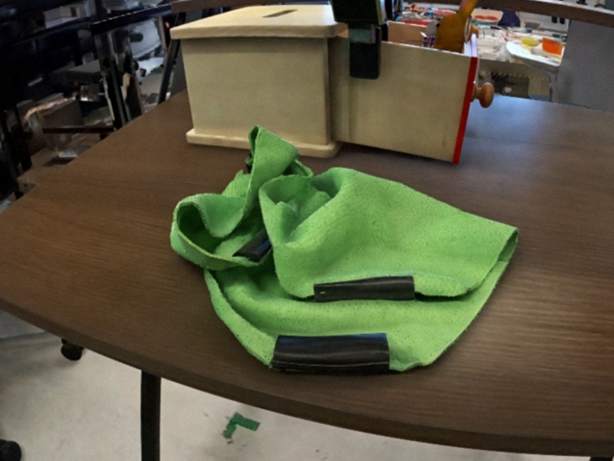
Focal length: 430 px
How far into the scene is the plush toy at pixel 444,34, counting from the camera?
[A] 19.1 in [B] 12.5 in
B
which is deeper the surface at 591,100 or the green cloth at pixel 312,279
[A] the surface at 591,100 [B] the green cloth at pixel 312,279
A
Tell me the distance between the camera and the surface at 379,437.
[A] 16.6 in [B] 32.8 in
B
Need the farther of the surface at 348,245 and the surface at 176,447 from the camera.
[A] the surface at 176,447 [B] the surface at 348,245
A
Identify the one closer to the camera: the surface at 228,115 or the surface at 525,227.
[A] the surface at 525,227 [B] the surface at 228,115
A
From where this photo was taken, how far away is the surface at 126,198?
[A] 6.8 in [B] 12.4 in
B
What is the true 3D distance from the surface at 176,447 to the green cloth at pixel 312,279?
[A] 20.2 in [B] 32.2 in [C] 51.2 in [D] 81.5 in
B
